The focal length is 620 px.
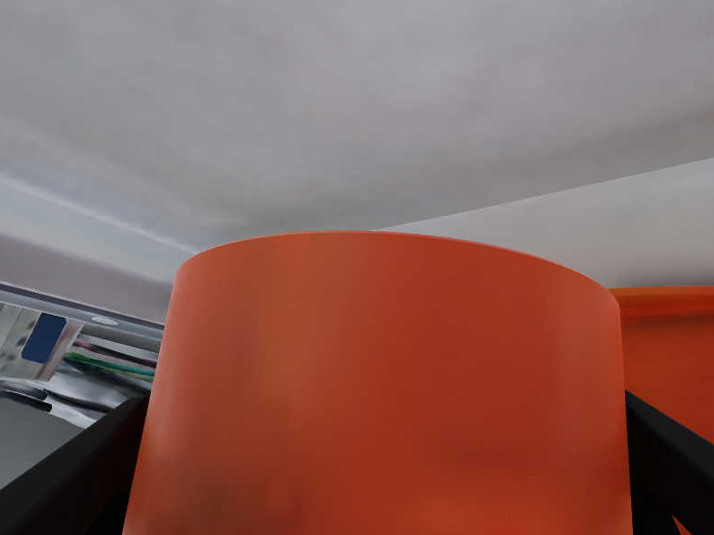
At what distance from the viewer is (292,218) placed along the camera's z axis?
32.7 cm

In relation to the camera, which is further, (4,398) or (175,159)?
(4,398)

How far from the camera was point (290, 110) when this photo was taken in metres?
0.23

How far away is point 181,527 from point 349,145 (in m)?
0.19

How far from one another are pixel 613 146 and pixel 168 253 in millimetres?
232

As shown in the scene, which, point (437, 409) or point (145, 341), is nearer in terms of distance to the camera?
point (437, 409)

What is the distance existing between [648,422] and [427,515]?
0.04 meters

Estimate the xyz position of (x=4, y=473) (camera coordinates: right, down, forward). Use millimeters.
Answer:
(-848, 495, 1540)

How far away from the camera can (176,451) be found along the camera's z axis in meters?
0.07

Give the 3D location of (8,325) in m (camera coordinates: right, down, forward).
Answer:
(-0.232, 0.038, 0.424)

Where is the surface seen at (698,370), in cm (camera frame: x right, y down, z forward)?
(9.0, 2.7, 16.1)

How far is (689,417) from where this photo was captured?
160 millimetres

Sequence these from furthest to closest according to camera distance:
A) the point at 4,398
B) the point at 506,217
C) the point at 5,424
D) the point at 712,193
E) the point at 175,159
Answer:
the point at 5,424 > the point at 4,398 > the point at 175,159 > the point at 506,217 > the point at 712,193

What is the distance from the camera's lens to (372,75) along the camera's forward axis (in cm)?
20.1

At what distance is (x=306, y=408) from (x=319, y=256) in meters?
0.02

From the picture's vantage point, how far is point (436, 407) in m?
0.07

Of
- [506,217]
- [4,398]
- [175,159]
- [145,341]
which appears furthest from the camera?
[145,341]

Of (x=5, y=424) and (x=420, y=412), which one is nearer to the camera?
(x=420, y=412)

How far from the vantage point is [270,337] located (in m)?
0.07

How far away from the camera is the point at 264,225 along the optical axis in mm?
340

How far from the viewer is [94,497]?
0.281ft

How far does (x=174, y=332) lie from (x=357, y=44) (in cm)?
12.9

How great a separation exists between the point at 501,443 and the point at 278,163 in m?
0.22
